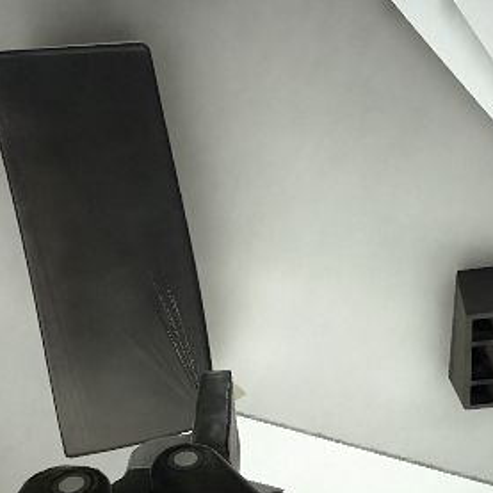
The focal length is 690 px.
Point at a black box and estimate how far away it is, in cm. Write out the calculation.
Position in the image: (118, 267)
Opposite edges: (25, 256), (188, 220)
Size in the image = sqrt((188 - 25)**2 + (256 - 220)**2) = 167 px
Physical size ~ 5.0 cm
Distance = focal length * physical size / size in the image = 690 * 5.0 / 167 = 20.7 cm
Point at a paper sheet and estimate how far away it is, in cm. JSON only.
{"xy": [490, 82], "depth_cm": 23.0}
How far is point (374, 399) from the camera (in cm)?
28.9
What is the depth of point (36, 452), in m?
0.297
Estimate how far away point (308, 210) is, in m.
0.252
